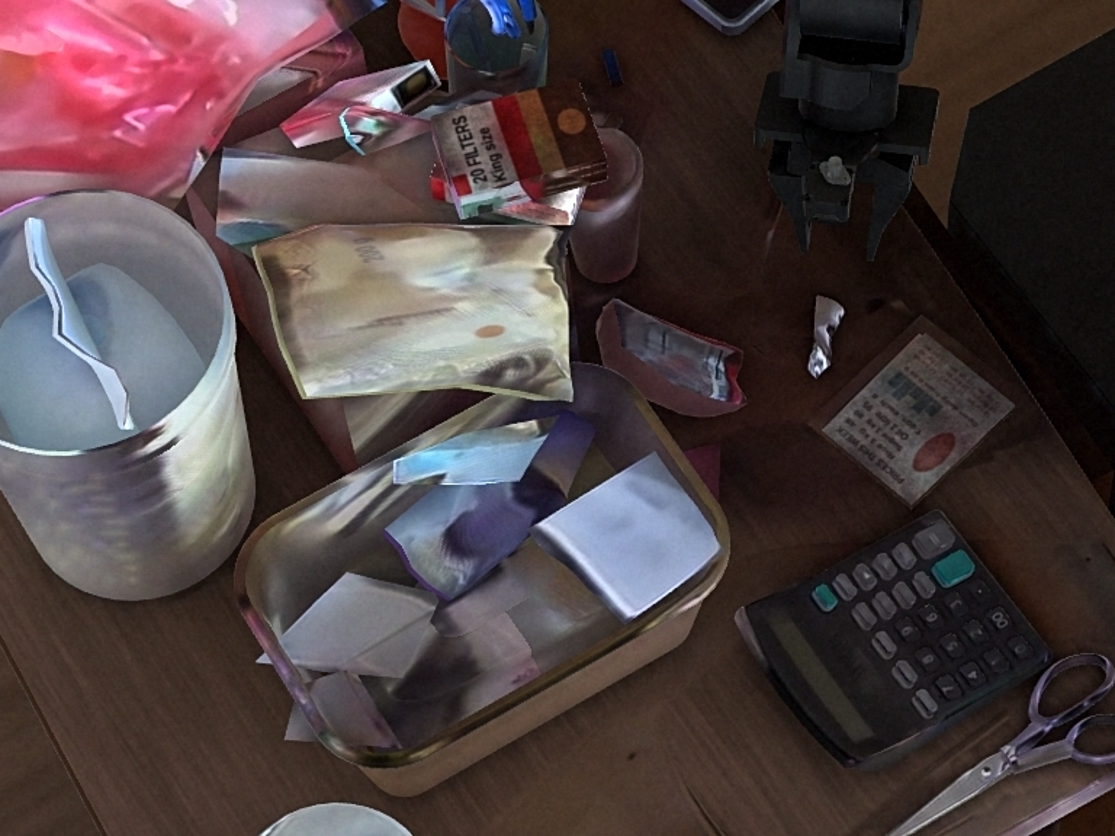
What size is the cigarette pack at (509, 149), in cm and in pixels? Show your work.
True size ≈ 9.0 cm
Edge pixels: (442, 168), (595, 127)
Size in pixels = √((595 − 442)² + (168 − 127)²) = 158 px
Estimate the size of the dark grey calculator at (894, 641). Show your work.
True size ≈ 11.9 cm
Edge pixels: (842, 560), (949, 728)
Size in pixels = √((949 − 842)² + (728 − 560)²) = 199 px
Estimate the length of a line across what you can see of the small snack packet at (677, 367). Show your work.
True size ≈ 9.8 cm
Edge pixels: (596, 334), (744, 395)
Size in pixels = √((744 − 596)² + (395 − 334)²) = 160 px
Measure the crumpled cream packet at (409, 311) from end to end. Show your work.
True size ≈ 16.8 cm
Edge pixels: (270, 310), (567, 313)
Size in pixels = √((567 − 270)² + (313 − 310)²) = 297 px
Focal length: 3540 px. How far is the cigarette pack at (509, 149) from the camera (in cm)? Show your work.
Depth = focal length × true size / size in pixels = 3540 × 9.0 / 158 = 201.6 cm
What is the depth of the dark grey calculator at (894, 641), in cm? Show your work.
Depth = focal length × true size / size in pixels = 3540 × 11.9 / 199 = 211.7 cm
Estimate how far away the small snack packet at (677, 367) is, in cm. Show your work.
Depth = focal length × true size / size in pixels = 3540 × 9.8 / 160 = 216.8 cm
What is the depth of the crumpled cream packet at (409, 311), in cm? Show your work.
Depth = focal length × true size / size in pixels = 3540 × 16.8 / 297 = 200.2 cm
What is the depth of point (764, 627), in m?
2.033
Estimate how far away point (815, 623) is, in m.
2.049
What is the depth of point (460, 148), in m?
2.013
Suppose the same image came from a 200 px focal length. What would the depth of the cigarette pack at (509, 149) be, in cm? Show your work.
Depth = focal length × true size / size in pixels = 200 × 9.0 / 158 = 11.4 cm
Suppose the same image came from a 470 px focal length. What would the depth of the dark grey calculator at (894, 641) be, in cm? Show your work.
Depth = focal length × true size / size in pixels = 470 × 11.9 / 199 = 28.1 cm
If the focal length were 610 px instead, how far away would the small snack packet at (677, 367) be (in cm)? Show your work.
Depth = focal length × true size / size in pixels = 610 × 9.8 / 160 = 37.4 cm
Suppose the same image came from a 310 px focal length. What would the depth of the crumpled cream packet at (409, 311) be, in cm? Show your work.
Depth = focal length × true size / size in pixels = 310 × 16.8 / 297 = 17.5 cm
